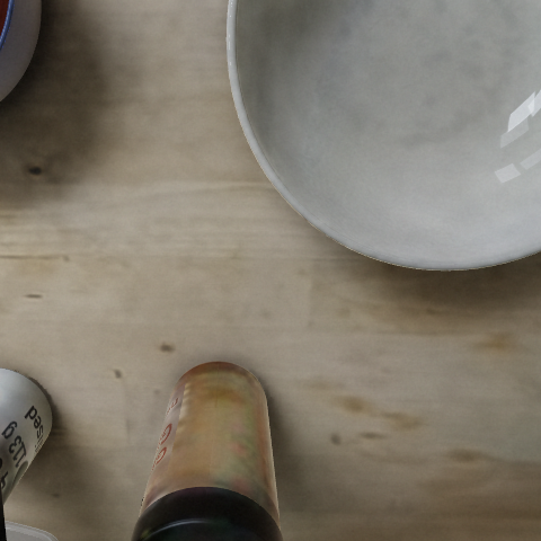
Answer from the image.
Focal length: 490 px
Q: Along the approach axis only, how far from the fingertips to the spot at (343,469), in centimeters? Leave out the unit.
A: 16.0
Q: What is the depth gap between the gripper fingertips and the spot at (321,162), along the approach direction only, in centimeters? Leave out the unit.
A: 13.1
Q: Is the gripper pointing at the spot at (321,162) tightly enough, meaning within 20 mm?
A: no
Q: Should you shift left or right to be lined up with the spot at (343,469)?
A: right
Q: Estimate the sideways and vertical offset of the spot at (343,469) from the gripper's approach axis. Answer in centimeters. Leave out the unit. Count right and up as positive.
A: [5.5, -10.8]
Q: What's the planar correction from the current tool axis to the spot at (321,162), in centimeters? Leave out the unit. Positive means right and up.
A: [3.1, 4.2]
